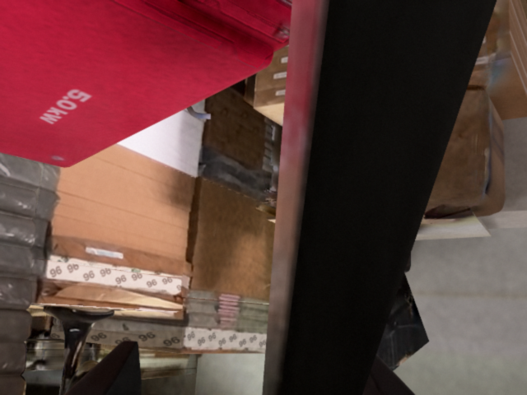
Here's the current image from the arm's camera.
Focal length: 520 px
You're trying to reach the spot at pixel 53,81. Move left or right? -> It's left for the spot at pixel 53,81.
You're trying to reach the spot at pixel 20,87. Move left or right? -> It's left for the spot at pixel 20,87.
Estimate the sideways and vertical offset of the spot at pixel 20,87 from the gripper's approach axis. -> You'd move 20.9 cm left and 4.9 cm down.
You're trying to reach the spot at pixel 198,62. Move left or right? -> It's left for the spot at pixel 198,62.
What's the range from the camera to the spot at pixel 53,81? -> Depth: 44.5 cm.
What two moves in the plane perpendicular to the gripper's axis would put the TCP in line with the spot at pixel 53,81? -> Go 17.3 cm left and 4.0 cm down.
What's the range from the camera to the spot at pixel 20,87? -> Close to 46.2 cm.
